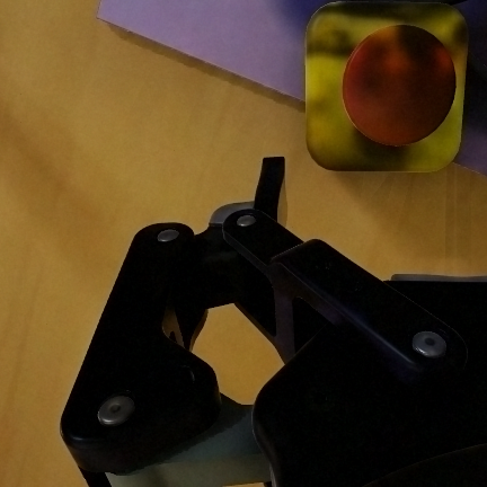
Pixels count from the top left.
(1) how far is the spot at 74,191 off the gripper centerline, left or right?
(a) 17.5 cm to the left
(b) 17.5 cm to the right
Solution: (a) 17.5 cm to the left
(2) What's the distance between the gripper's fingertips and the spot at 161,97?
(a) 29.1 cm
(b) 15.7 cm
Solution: (b) 15.7 cm
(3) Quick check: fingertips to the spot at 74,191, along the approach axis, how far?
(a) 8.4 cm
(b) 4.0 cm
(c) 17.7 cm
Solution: (a) 8.4 cm
